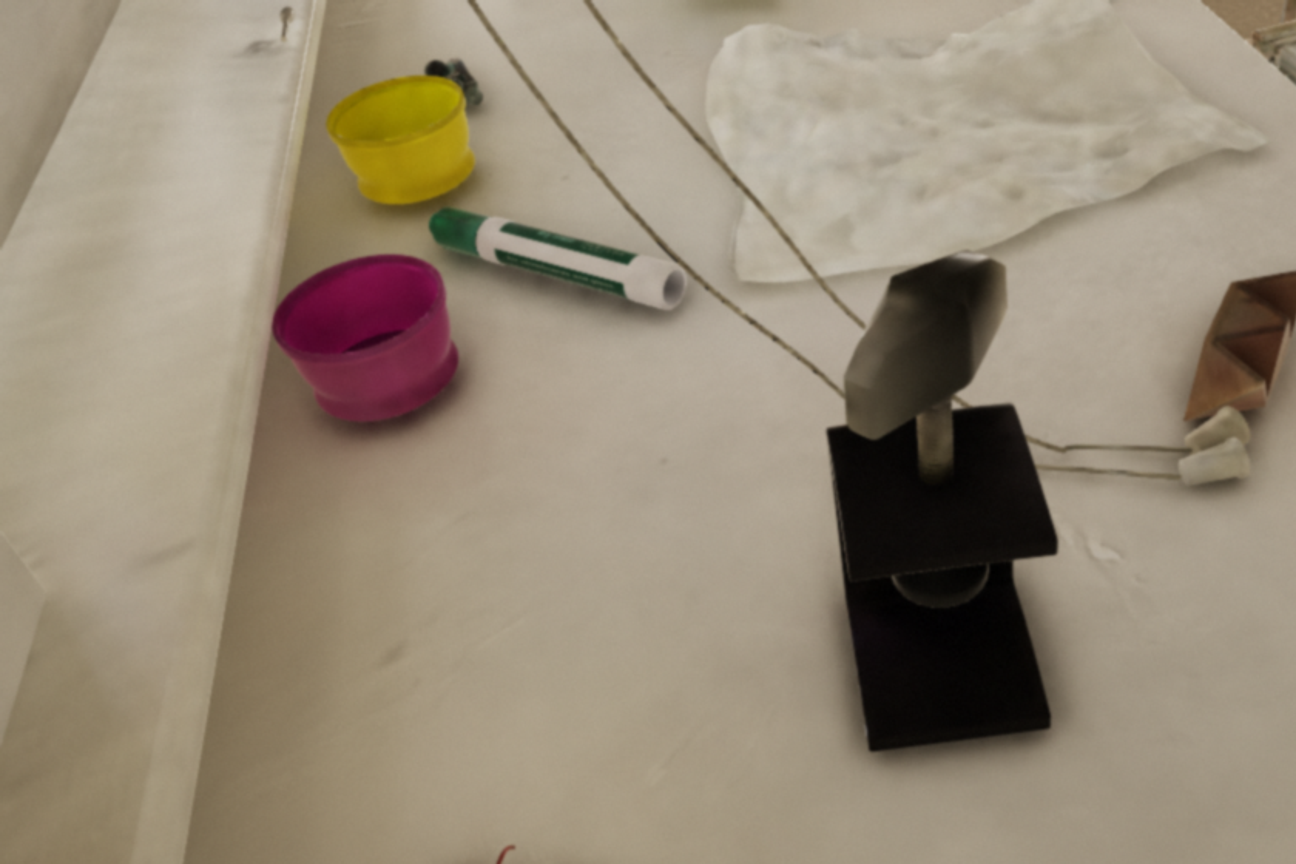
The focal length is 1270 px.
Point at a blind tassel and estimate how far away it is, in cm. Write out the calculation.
Pixel: (1211, 465)
Opposite edges: (1178, 465), (1247, 456)
Size in the image = sqrt((1247 - 1178)^2 + (465 - 456)^2) = 70 px
Physical size: about 2.0 cm
Depth = focal length * physical size / size in the image = 1270 * 2.0 / 70 = 36.3 cm
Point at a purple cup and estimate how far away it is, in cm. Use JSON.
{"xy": [378, 323], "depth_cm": 47.3}
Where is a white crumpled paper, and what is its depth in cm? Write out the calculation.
Pixel: (1029, 94)
Opposite edges: (725, 159), (1192, 95)
Size in the image = sqrt((1192 - 725)^2 + (159 - 95)^2) = 471 px
Physical size: about 20.2 cm
Depth = focal length * physical size / size in the image = 1270 * 20.2 / 471 = 54.5 cm
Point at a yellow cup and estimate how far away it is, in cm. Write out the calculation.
Pixel: (415, 164)
Opposite edges: (342, 155), (467, 124)
Size in the image = sqrt((467 - 342)^2 + (155 - 124)^2) = 129 px
Physical size: about 5.4 cm
Depth = focal length * physical size / size in the image = 1270 * 5.4 / 129 = 53.2 cm
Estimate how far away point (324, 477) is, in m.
0.432
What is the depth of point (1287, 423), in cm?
40.0
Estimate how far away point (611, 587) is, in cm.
38.1
